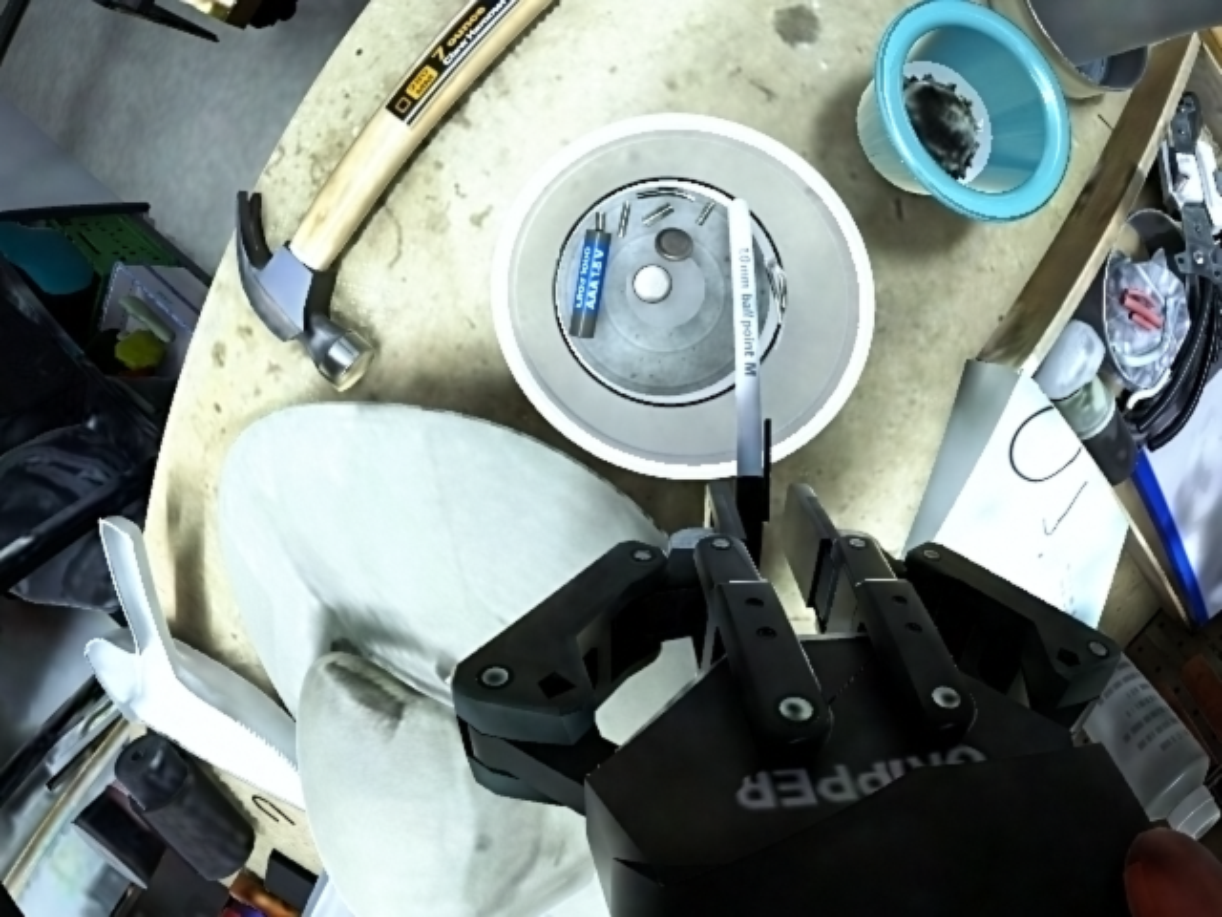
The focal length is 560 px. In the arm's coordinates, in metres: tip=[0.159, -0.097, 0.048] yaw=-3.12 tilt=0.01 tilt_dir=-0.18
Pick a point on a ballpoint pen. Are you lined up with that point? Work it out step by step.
Ballpoint pen: pixel (743, 316)
Where the gripper would land: (750, 501)
Offset right in the image ≈ -0.003 m
Offset up in the image ≈ 0.056 m
Image right, in the arm's axes = (cos(yaw), sin(yaw)) = (cos(-3.12), sin(-3.12)) = (-1.000, -0.022)
Image up, in the arm's axes = (-sin(yaw), cos(yaw)) = (0.022, -1.000)
Move = offset right × image right + offset up × image up = -0.003 × (-1.000, -0.022) + 0.056 × (0.022, -1.000) = (0.004, -0.056) m
Target = tip + move = (0.159, -0.097) + (0.004, -0.056) = (0.163, -0.153) m
Distance to move = √(0.004² + (-0.056)²) = 0.056 m
Lined up (within 0.02 m)? 0.056 ≥ 0.02, so no
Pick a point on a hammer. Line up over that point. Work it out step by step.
Hammer: pixel (470, 33)
Where the gripper would land: (750, 501)
Offset right in the image ≈ -0.106 m
Offset up in the image ≈ 0.169 m
Image right, in the arm's axes = (cos(yaw), sin(yaw)) = (cos(-3.12), sin(-3.12)) = (-1.000, -0.022)
Image up, in the arm's axes = (-sin(yaw), cos(yaw)) = (0.022, -1.000)
Move = offset right × image right + offset up × image up = -0.106 × (-1.000, -0.022) + 0.169 × (0.022, -1.000) = (0.110, -0.167) m
Target = tip + move = (0.159, -0.097) + (0.110, -0.167) = (0.269, -0.264) m
Distance to move = √(0.110² + (-0.167)²) = 0.200 m
Lined up already (within 0.02 m)? 0.200 ≥ 0.02, so no
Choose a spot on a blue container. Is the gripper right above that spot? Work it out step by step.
Blue container: pixel (1022, 134)
Where the gripper would land: (750, 501)
Offset right in the image ≈ 0.106 m
Offset up in the image ≈ 0.139 m
Image right, in the arm's axes = (cos(yaw), sin(yaw)) = (cos(-3.12), sin(-3.12)) = (-1.000, -0.022)
Image up, in the arm's axes = (-sin(yaw), cos(yaw)) = (0.022, -1.000)
Move = offset right × image right + offset up × image up = 0.106 × (-1.000, -0.022) + 0.139 × (0.022, -1.000) = (-0.103, -0.141) m
Target = tip + move = (0.159, -0.097) + (-0.103, -0.141) = (0.056, -0.238) m
Distance to move = √((-0.103)² + (-0.141)²) = 0.175 m
Lined up (within 0.02 m)? 0.175 ≥ 0.02, so no
